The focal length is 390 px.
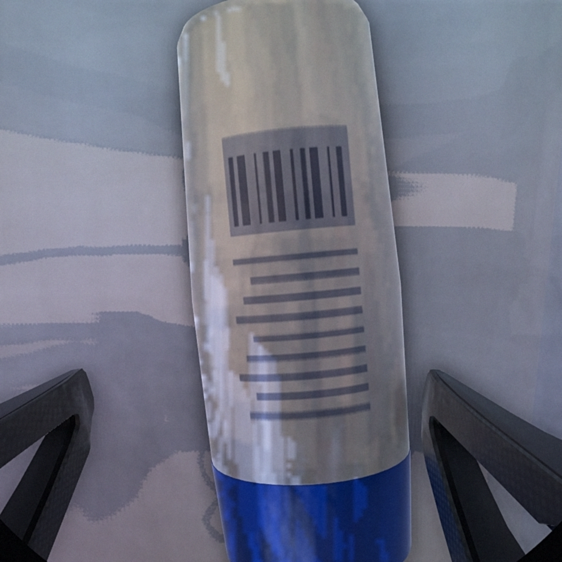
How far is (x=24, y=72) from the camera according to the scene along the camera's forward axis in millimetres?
119

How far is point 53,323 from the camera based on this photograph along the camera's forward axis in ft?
0.414

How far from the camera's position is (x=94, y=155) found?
12.5cm

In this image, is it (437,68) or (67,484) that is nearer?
(67,484)

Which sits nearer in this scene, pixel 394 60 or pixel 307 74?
pixel 307 74

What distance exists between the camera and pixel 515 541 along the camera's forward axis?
0.082 meters

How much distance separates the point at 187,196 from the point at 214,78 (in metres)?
0.030

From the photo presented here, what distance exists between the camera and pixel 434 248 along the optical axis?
12.3 cm

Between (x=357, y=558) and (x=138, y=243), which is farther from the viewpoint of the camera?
(x=138, y=243)

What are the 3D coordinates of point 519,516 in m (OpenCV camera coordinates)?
(0.070, 0.069, 0.113)

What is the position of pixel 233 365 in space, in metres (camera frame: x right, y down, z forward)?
(-0.012, 0.021, 0.098)

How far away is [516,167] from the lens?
0.370 ft

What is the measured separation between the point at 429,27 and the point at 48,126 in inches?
4.86

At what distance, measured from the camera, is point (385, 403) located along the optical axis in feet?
0.323

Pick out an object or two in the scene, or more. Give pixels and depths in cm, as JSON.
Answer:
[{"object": "white bottle", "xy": [326, 425], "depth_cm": 9.5}]

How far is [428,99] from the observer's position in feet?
0.399

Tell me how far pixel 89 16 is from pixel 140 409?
0.128 m

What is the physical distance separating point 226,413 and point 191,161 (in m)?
0.067
